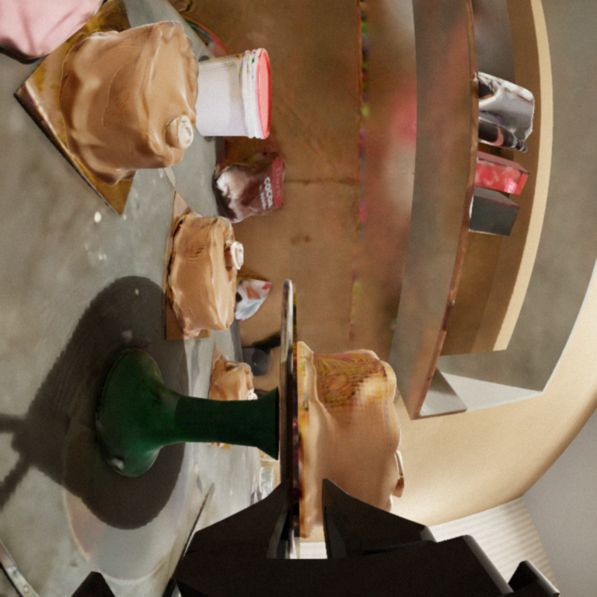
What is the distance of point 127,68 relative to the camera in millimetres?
133

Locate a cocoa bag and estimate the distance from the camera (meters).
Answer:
(248,184), 0.582 meters

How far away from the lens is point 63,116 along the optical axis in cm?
13.3

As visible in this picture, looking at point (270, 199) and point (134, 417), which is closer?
point (134, 417)

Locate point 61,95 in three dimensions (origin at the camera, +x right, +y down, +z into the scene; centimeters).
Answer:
(-16.6, -14.3, 12.2)

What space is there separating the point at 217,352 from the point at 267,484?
0.92 metres

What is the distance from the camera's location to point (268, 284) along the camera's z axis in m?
0.84

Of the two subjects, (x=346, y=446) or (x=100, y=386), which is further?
(x=100, y=386)

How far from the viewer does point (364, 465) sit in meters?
0.14

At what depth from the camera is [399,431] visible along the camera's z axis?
0.15 meters

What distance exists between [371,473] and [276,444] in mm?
164

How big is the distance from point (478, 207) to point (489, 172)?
0.259ft

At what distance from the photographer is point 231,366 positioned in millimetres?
604

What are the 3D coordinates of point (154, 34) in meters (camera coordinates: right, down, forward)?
(-0.102, -0.186, 0.129)

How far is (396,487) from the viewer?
0.16 meters

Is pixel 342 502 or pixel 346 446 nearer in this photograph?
pixel 342 502

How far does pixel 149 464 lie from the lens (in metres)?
0.26

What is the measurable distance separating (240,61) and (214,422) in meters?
0.52
